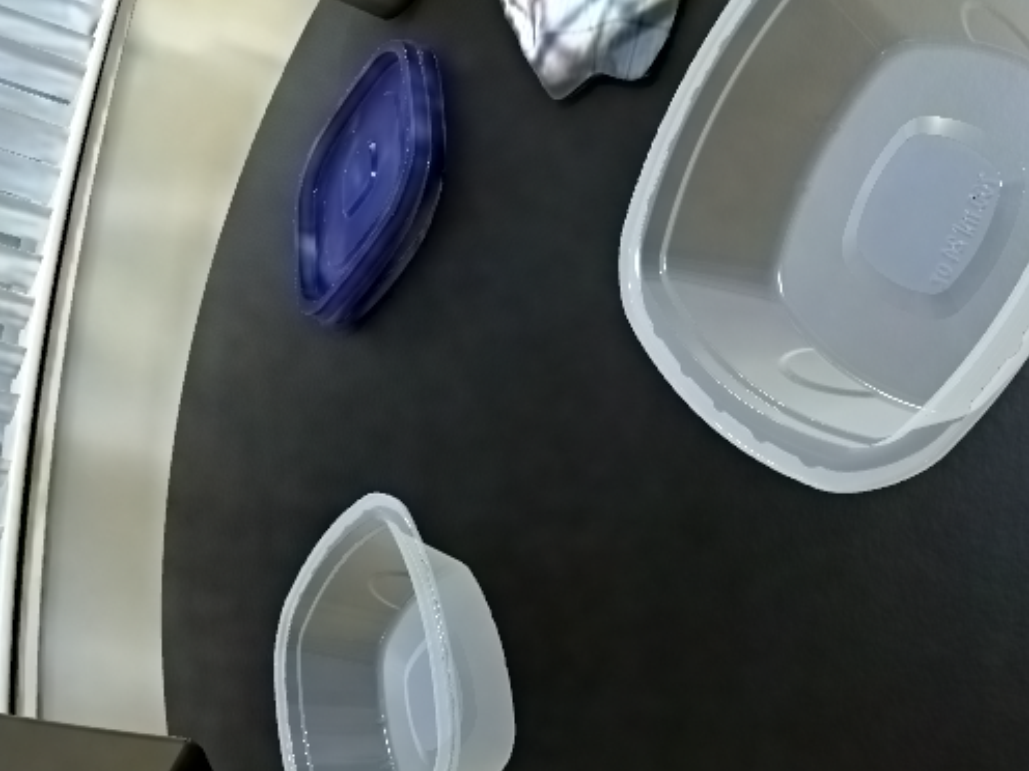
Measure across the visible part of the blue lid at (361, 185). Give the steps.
True size ≈ 20.6 cm
Endpoints: (315, 323), (410, 39)
Size in the image = √((410 − 315)² + (323 − 39)²) = 299 px
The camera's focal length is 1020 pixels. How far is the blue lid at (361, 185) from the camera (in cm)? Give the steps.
Depth = focal length × true size / size in the image = 1020 × 20.6 / 299 = 70.3 cm
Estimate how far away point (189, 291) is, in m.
1.39
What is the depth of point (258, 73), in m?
1.67
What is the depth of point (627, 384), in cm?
44.1
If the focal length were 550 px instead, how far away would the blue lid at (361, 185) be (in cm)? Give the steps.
Depth = focal length × true size / size in the image = 550 × 20.6 / 299 = 37.9 cm
